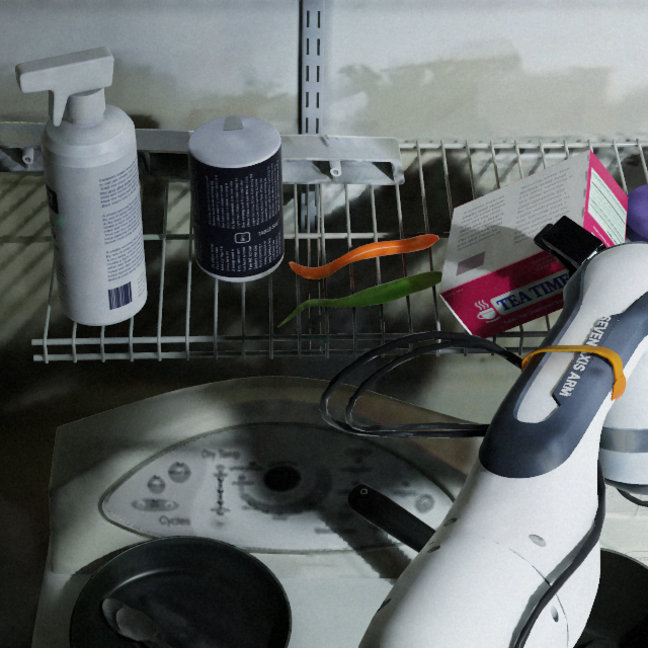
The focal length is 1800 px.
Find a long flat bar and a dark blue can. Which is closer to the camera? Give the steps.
Long flat bar: at (387, 168), depth: about 180.1 cm
Dark blue can: at (252, 229), depth: about 163.1 cm
Comparison: 163.1 < 180.1
Closer: dark blue can
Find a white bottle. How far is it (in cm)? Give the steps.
Pixel: (90, 254)
Opposite edges: (49, 220), (140, 211)
Span in pixels = sqrt((140 - 49)^2 + (220 - 211)^2) = 91 px
Real span: about 7.8 cm
Depth = focal length * real span / span in pixels = 1800 * 7.8 / 91 = 154.3 cm
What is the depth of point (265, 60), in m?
1.792
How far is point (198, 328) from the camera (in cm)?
202.9
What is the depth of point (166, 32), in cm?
176.3
